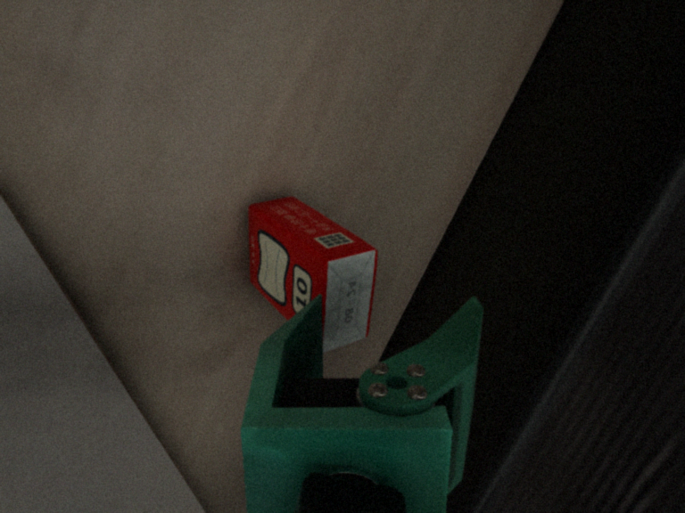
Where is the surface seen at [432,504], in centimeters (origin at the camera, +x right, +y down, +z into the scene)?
(2.2, 6.1, 12.8)

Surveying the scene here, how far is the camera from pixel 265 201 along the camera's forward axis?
268 mm

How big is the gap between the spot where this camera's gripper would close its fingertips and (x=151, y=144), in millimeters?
123

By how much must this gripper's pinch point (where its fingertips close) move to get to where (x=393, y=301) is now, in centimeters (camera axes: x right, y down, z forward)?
(3.0, 0.3, 15.6)

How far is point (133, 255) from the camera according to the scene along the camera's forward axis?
24.7cm

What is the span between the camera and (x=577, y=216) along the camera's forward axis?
29.1cm

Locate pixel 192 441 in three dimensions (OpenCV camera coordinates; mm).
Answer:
(-92, 113, 315)

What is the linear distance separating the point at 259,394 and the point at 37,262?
13.9 centimetres

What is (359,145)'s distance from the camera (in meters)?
0.289

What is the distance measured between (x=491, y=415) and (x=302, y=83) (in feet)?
0.702

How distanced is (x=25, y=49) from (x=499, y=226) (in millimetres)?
262

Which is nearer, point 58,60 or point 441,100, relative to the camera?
point 58,60

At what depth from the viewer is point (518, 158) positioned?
32.7 centimetres

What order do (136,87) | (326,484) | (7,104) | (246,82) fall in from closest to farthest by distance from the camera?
(326,484) → (7,104) → (136,87) → (246,82)

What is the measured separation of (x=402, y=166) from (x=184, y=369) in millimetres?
173

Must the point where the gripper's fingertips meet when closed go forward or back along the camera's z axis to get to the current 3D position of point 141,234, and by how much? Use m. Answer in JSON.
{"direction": "forward", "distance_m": 0.042}

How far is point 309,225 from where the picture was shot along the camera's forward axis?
0.788ft

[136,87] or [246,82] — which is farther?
[246,82]

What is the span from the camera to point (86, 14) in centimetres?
19.7

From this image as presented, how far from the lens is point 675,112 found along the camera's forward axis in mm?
264

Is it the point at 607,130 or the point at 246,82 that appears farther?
the point at 607,130

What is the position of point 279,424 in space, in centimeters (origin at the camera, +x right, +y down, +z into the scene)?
(-1.5, 3.9, 12.1)

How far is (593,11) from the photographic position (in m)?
0.311

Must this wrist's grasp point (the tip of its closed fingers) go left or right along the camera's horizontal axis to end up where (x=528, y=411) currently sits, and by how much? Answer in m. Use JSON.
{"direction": "right", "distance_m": 0.097}

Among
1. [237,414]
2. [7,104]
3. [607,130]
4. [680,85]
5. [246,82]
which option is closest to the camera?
[7,104]

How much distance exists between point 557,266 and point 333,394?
200 mm

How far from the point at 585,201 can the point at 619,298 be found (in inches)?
2.21
